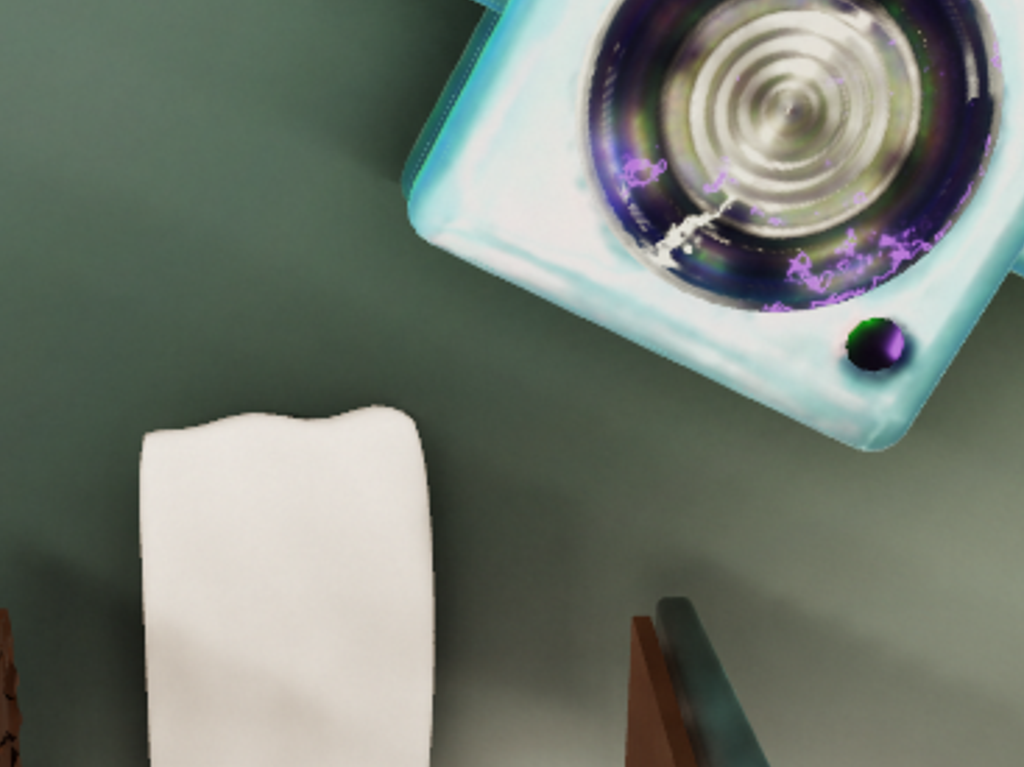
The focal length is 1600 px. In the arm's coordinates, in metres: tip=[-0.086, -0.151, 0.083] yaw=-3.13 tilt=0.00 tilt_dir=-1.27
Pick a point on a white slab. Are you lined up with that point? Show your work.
White slab: at (258, 681)
Going straight down, the gripper lands at: (328, 645)
Offset right in the picture ≈ -0.009 m
Offset up in the picture ≈ -0.006 m
Picture right, in the arm's axes = (cos(yaw), sin(yaw)) = (cos(-3.13), sin(-3.13)) = (-1.000, -0.012)
Picture up, in the arm's axes = (-sin(yaw), cos(yaw)) = (0.012, -1.000)
Move = offset right × picture right + offset up × picture up = -0.009 × (-1.000, -0.012) + (-0.006) × (0.012, -1.000) = (0.009, 0.006) m
Target = tip + move = (-0.086, -0.151) + (0.009, 0.006) = (-0.077, -0.145) m
Distance to move = √(0.009² + 0.006²) = 0.011 m
Lined up (within 0.02 m)? 0.011 < 0.02, so yes
